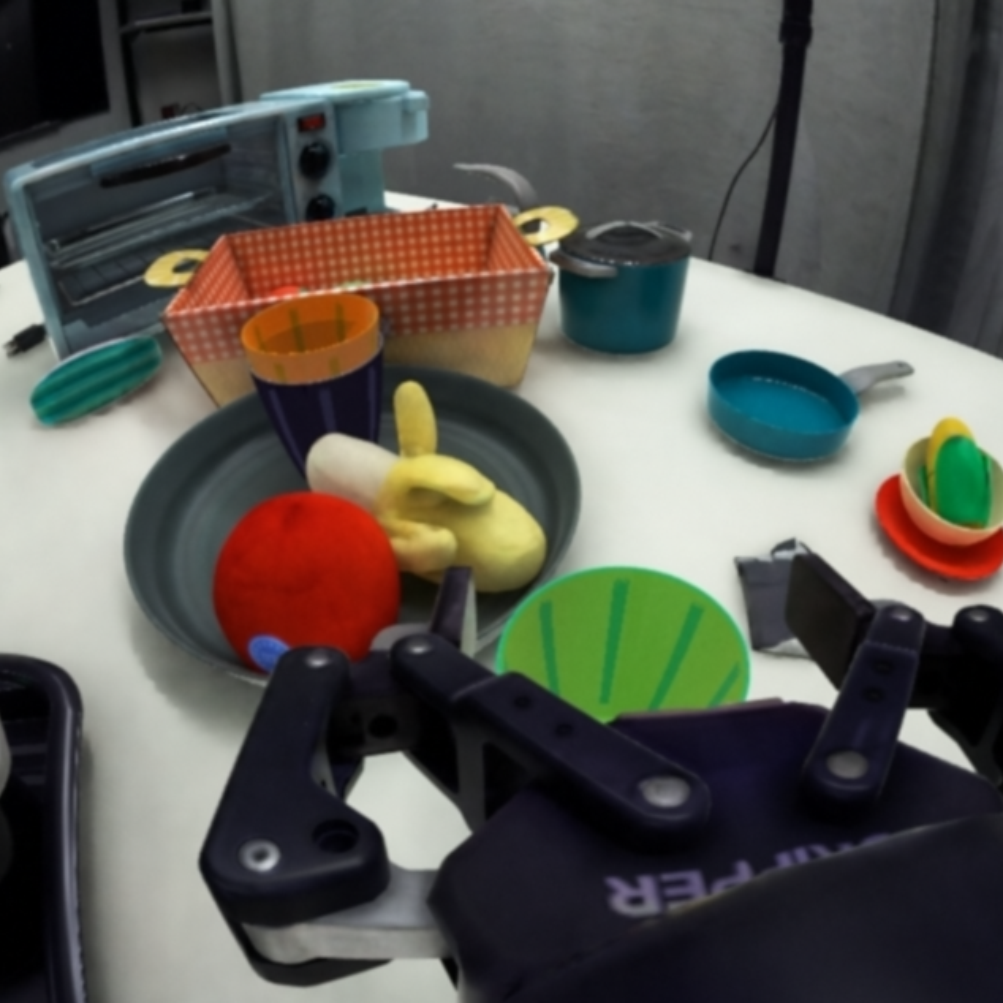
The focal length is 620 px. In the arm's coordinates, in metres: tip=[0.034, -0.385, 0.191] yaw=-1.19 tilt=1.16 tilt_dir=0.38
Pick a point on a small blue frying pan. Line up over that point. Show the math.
Small blue frying pan: pixel (764, 416)
Spot straight below the gripper: (595, 742)
Gap right in the image: about 0.147 m
Gap up in the image: about 0.236 m
Image right, in the arm's axes = (cos(yaw), sin(yaw)) = (cos(-1.19), sin(-1.19)) = (0.372, -0.928)
Image up, in the arm's axes = (-sin(yaw), cos(yaw)) = (0.928, 0.372)
Move = gap right * image right + gap up * image up = 0.147 * (0.372, -0.928) + 0.236 * (0.928, 0.372) = (0.274, -0.049) m
Goal = tip + move = (0.034, -0.385) + (0.274, -0.049) = (0.308, -0.434) m
Distance to move = sqrt(0.274^2 + (-0.049)^2) = 0.278 m
Lined up already (within 0.02 m)? 0.278 >= 0.02, so no
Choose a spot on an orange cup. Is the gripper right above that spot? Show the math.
Orange cup: pixel (350, 320)
Spot straight below the gripper: (595, 742)
Gap right in the image: about -0.131 m
Gap up in the image: about 0.215 m
Image right, in the arm's axes = (cos(yaw), sin(yaw)) = (cos(-1.19), sin(-1.19)) = (0.372, -0.928)
Image up, in the arm's axes = (-sin(yaw), cos(yaw)) = (0.928, 0.372)
Move = gap right * image right + gap up * image up = -0.131 * (0.372, -0.928) + 0.215 * (0.928, 0.372) = (0.151, 0.202) m
Goal = tip + move = (0.034, -0.385) + (0.151, 0.202) = (0.185, -0.183) m
Distance to move = sqrt(0.151^2 + 0.202^2) = 0.252 m
Lined up (within 0.02 m)? 0.252 >= 0.02, so no
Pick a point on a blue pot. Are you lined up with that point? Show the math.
Blue pot: pixel (657, 293)
Spot straight below the gripper: (595, 742)
Gap right in the image: about 0.078 m
Gap up in the image: about 0.329 m
Image right, in the arm's axes = (cos(yaw), sin(yaw)) = (cos(-1.19), sin(-1.19)) = (0.372, -0.928)
Image up, in the arm's axes = (-sin(yaw), cos(yaw)) = (0.928, 0.372)
Move = gap right * image right + gap up * image up = 0.078 * (0.372, -0.928) + 0.329 * (0.928, 0.372) = (0.334, 0.050) m
Goal = tip + move = (0.034, -0.385) + (0.334, 0.050) = (0.368, -0.335) m
Distance to move = sqrt(0.334^2 + 0.050^2) = 0.338 m
Lined up (within 0.02 m)? 0.338 >= 0.02, so no
